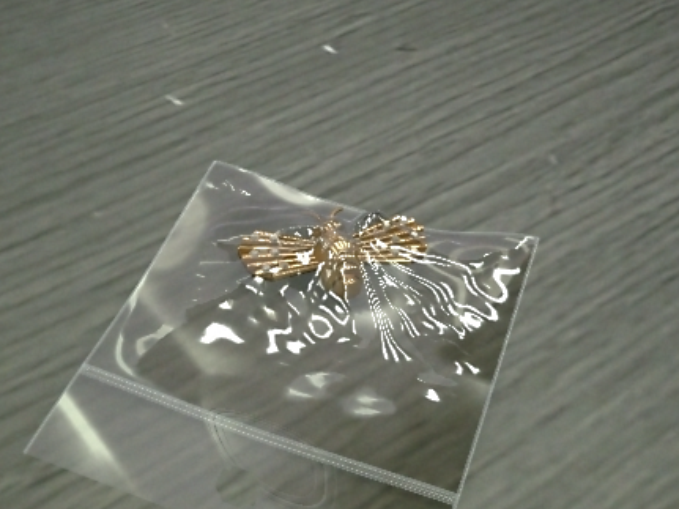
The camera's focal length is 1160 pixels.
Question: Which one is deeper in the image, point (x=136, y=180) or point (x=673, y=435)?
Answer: Point (x=136, y=180)

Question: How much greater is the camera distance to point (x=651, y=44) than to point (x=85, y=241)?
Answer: 5.5 centimetres

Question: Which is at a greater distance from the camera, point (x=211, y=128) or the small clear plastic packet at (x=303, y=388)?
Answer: Point (x=211, y=128)

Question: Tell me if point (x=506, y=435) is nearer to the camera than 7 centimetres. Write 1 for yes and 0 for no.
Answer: 0

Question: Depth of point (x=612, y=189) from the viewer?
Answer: 20.7 centimetres

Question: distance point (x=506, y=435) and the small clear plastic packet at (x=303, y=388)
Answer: 3.0 centimetres

